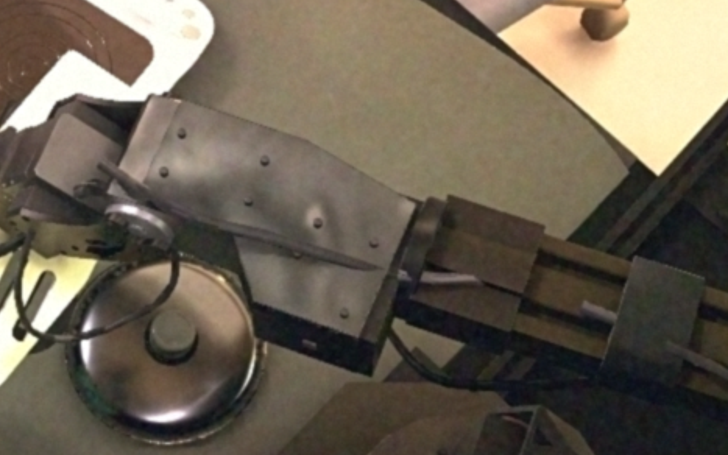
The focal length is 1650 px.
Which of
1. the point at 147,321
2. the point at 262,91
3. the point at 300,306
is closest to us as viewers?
the point at 300,306

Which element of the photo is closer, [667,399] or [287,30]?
[667,399]

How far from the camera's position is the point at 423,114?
108.8cm

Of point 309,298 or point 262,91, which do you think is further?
point 262,91

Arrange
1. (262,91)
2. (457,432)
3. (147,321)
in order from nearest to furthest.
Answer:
(457,432)
(147,321)
(262,91)

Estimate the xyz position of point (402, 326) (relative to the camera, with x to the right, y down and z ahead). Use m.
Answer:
(0.024, 0.062, 1.029)

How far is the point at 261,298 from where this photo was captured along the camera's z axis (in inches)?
22.43

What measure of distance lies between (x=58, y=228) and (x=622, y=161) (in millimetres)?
567

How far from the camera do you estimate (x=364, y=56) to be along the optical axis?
1096 millimetres

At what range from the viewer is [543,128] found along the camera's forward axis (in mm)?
1102

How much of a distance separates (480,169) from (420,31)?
10.5cm

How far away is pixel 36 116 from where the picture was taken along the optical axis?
0.708 meters

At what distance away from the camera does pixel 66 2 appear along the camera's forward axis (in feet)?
3.374

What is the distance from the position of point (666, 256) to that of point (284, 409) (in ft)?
0.911

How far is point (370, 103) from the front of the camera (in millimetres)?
1083

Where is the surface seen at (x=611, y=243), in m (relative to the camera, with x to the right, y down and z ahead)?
(0.158, 0.010, 1.059)

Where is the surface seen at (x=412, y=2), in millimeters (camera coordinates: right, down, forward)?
(33, -153, 1118)

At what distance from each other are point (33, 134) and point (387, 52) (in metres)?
0.488

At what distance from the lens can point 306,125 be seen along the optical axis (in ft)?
3.505

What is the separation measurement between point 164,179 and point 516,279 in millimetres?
130

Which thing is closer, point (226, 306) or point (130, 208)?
point (130, 208)

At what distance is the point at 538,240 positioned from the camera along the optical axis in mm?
589

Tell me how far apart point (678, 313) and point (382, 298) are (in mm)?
103
